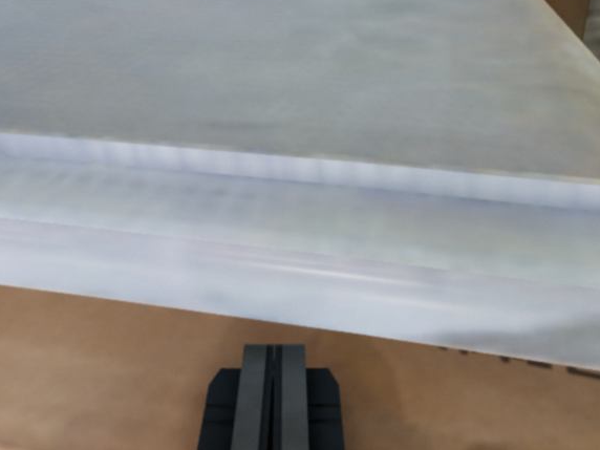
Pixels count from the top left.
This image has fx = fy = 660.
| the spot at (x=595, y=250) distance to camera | 11 centimetres. |
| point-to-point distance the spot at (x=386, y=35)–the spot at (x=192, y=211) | 19 centimetres. |
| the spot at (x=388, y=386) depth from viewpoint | 17 centimetres. |
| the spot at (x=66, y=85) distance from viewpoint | 24 centimetres. |
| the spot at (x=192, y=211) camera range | 12 centimetres. |
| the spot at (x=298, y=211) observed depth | 12 centimetres. |
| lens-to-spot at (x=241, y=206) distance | 12 centimetres. |
